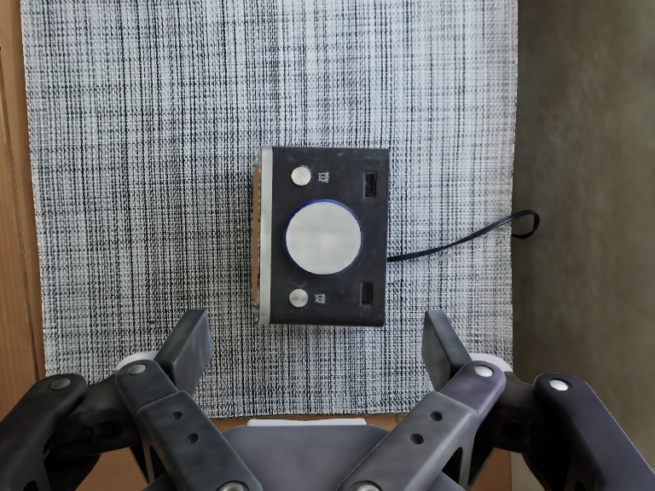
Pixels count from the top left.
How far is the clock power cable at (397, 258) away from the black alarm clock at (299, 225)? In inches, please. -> Roughly 3.6 inches.
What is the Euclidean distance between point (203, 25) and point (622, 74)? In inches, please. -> Roughly 11.1 inches.
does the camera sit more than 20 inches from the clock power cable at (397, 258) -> No.
